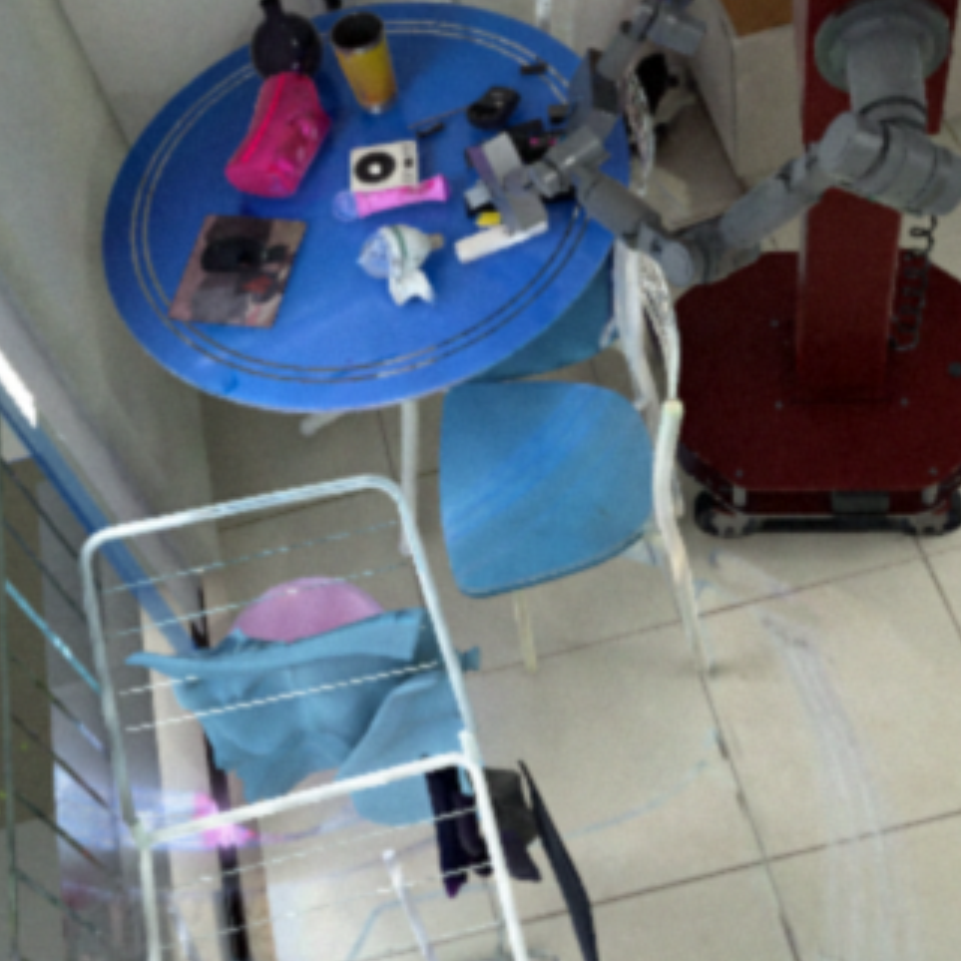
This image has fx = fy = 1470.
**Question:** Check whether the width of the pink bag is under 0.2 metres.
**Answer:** Yes

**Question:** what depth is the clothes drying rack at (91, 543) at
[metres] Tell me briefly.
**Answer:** Somewhere near 1.99 metres.

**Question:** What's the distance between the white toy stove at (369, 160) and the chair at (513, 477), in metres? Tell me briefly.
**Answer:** Roughly 0.58 metres.

